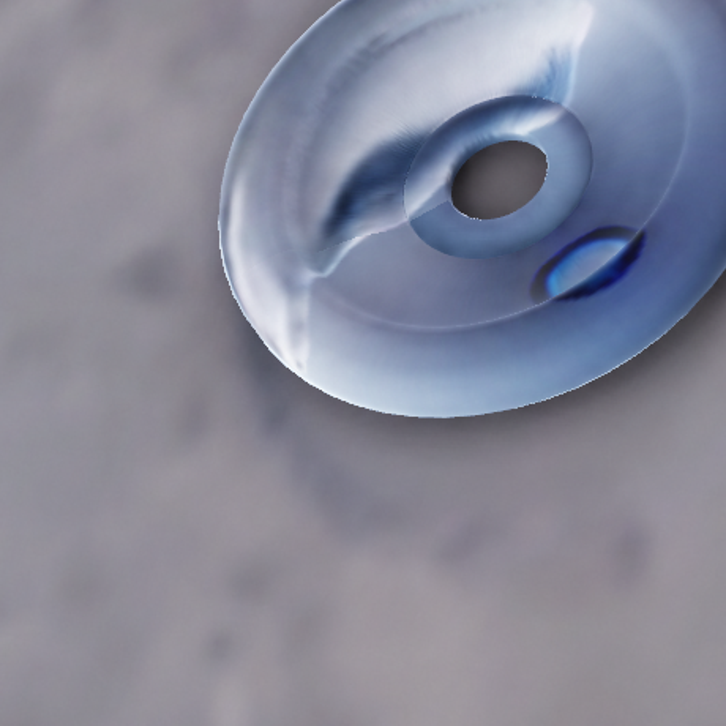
Tell me the distance between the camera and the surface at x=336, y=265.
(A) 790 mm
(B) 1729 mm
(C) 361 mm
C
Tell me the distance between the camera and the surface at x=311, y=234.
(A) 366 mm
(B) 202 mm
A
Tell me the distance between the camera and the surface at x=712, y=150.
(A) 341 mm
(B) 865 mm
(C) 214 mm
(D) 543 mm
A
